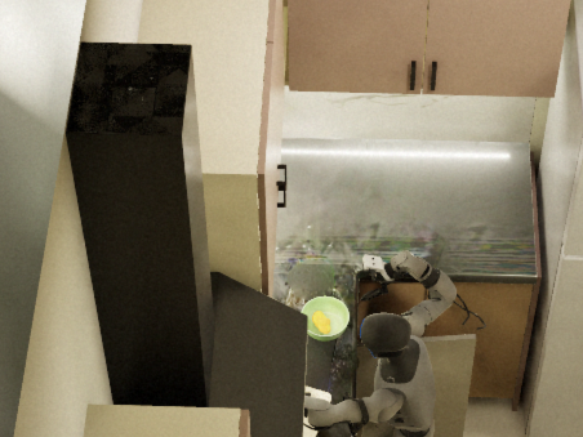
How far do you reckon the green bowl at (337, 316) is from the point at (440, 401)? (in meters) 0.5 metres
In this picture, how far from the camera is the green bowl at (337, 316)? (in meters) 5.2 metres
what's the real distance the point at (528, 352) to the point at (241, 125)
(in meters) 2.2 metres
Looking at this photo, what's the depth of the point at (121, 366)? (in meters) 3.8 metres
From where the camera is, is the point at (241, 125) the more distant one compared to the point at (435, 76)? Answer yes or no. no
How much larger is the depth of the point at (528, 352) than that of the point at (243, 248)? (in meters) 1.7 metres
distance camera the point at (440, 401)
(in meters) 5.5 metres
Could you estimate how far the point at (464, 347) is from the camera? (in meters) 5.2 metres
